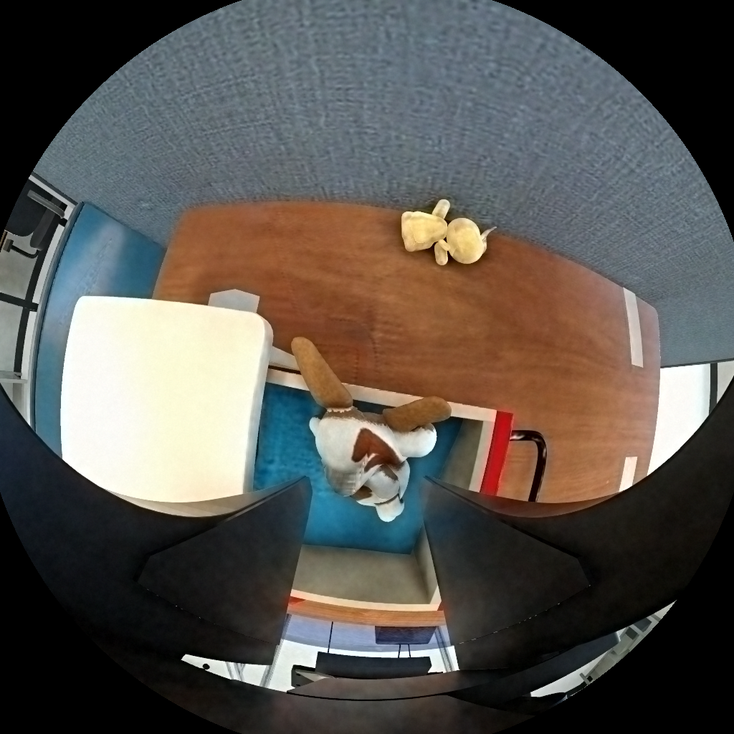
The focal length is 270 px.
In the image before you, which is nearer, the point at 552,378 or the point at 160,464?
the point at 160,464

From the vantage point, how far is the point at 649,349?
0.652 ft

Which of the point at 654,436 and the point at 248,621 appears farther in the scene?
the point at 654,436

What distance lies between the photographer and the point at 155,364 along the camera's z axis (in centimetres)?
9.0

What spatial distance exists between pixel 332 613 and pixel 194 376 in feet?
0.816

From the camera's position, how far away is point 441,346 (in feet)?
0.640

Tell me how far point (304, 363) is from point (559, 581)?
9.5cm

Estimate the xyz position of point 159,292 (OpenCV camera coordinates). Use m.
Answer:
(-0.200, -0.072, 0.197)

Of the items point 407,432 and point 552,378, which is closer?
point 407,432

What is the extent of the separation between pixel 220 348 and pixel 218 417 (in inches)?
1.02

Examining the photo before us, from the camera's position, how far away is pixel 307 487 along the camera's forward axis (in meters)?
0.099

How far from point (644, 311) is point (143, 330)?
47.2 centimetres

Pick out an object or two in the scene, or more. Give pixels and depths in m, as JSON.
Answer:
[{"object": "plush puppy", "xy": [373, 445], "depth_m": 0.090}]

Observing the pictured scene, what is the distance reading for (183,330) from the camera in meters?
0.091

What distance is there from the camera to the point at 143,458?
0.284ft

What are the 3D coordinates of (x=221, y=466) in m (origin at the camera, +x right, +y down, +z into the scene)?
(-0.055, 0.038, 0.087)

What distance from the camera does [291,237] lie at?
0.659ft

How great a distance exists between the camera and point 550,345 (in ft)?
0.645
